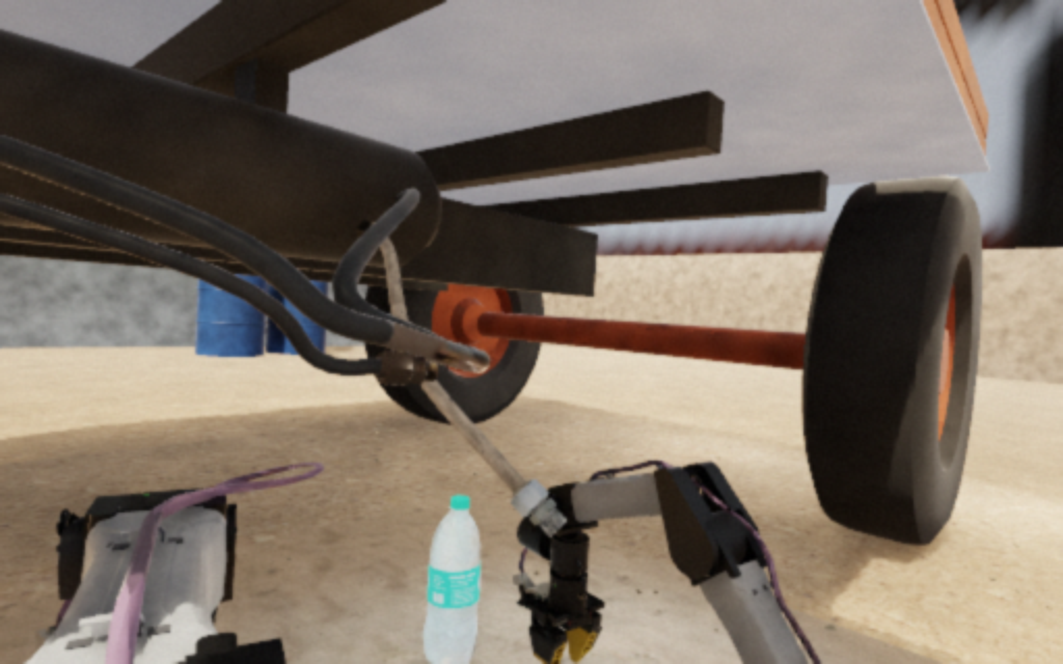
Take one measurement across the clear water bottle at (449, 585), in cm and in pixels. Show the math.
Actual span ≈ 8.1 cm
Opposite edges: (428, 584), (479, 587)
Span in the image = √((479 - 428)² + (587 - 584)²) = 51 px
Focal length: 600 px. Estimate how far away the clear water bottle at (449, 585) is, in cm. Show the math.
Distance = focal length × actual span / span in the image = 600 × 8.1 / 51 = 95.3 cm
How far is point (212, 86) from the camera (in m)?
0.82
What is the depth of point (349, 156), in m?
0.76
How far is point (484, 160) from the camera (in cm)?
130.2
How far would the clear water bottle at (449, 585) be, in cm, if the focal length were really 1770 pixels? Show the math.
Distance = focal length × actual span / span in the image = 1770 × 8.1 / 51 = 281.1 cm
